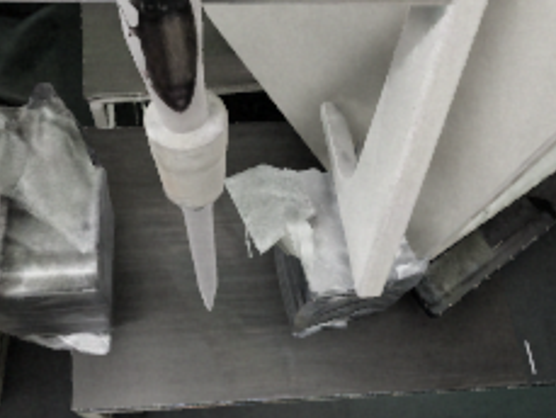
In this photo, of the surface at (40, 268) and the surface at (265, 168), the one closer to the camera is the surface at (40, 268).
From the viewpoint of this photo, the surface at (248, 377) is 0.510 metres away.
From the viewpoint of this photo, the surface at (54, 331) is 0.495 metres away.
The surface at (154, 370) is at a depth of 0.502 metres.
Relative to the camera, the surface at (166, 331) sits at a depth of 0.515 metres.
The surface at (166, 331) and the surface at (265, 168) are 0.164 metres apart.
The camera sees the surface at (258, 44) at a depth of 0.543 metres.
